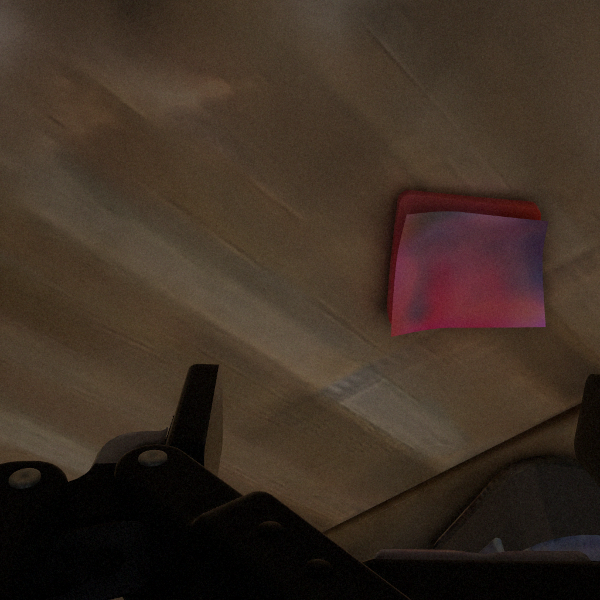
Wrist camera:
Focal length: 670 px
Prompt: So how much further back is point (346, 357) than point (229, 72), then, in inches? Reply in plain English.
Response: The extra depth of point (346, 357) over point (229, 72) is 3.8 in.

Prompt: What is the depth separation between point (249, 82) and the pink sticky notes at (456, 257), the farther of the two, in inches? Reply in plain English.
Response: The depth offset of the pink sticky notes at (456, 257) relative to point (249, 82) is 1.9 in.

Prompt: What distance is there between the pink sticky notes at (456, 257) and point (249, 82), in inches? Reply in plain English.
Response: The direct distance between the pink sticky notes at (456, 257) and point (249, 82) works out to 4.1 in.

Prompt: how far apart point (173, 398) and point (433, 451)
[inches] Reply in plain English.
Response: Point (173, 398) and point (433, 451) sit about 5.7 in from each other.

